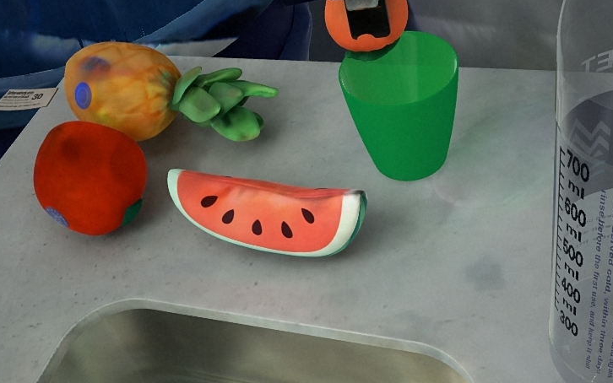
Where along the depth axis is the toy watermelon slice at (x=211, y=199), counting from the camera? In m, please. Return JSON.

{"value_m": 0.511}

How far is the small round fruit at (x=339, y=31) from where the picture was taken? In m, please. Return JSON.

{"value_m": 0.458}

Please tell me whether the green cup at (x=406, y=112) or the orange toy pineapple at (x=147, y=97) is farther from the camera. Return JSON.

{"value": "orange toy pineapple"}

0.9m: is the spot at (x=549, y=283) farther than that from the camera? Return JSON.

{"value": false}

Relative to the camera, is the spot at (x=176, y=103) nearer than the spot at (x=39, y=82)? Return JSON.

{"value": true}

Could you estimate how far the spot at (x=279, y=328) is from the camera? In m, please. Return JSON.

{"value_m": 0.500}

